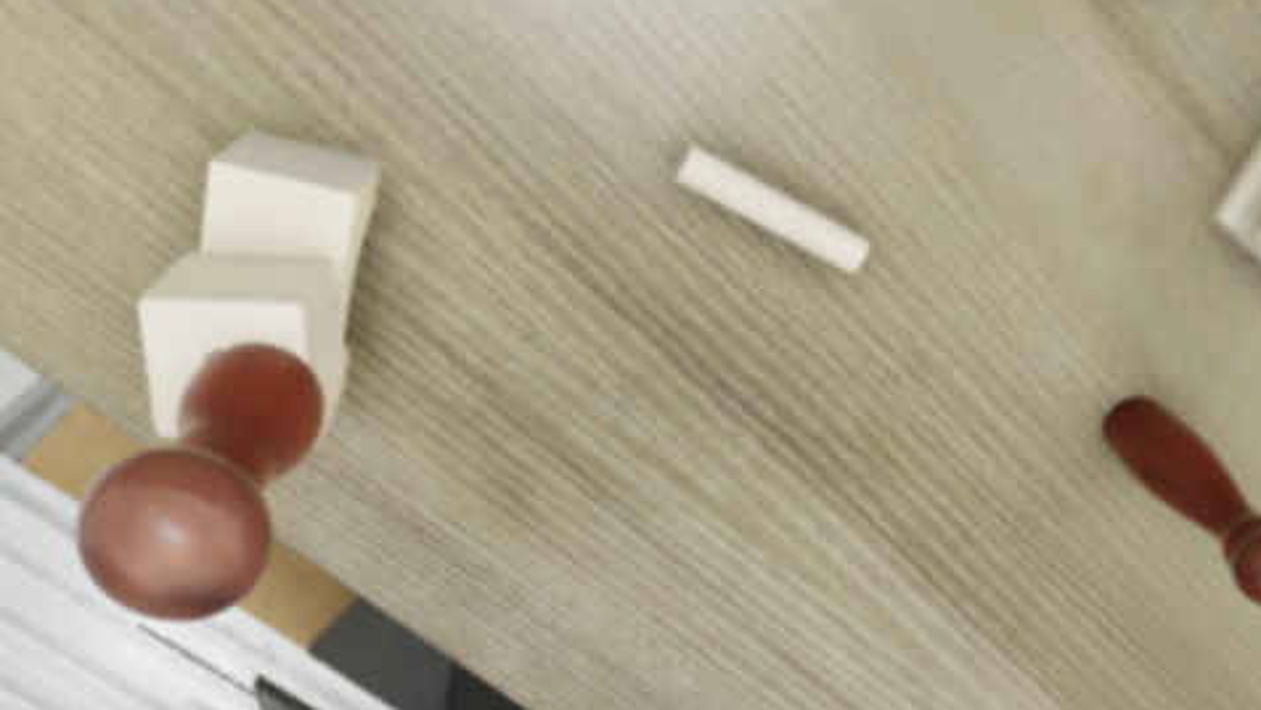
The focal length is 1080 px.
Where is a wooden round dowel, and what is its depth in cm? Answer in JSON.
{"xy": [698, 162], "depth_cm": 24.1}
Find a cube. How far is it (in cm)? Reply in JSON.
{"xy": [234, 313], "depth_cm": 19.8}
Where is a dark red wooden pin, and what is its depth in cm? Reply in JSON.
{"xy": [1206, 486], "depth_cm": 24.3}
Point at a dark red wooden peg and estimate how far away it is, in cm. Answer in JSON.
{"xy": [250, 401], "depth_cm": 18.4}
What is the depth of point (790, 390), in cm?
27.4
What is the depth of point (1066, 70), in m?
0.244
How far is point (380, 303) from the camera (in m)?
0.260
